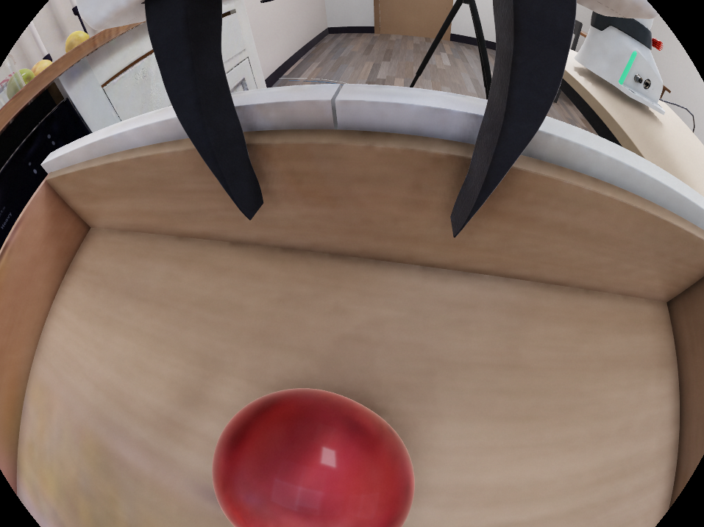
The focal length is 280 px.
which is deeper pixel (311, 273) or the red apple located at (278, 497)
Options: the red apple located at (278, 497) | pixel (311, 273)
pixel (311, 273)
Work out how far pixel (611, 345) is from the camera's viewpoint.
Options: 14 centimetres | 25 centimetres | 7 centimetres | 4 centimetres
14 centimetres
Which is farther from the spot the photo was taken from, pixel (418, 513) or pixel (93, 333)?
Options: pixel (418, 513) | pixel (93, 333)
pixel (93, 333)
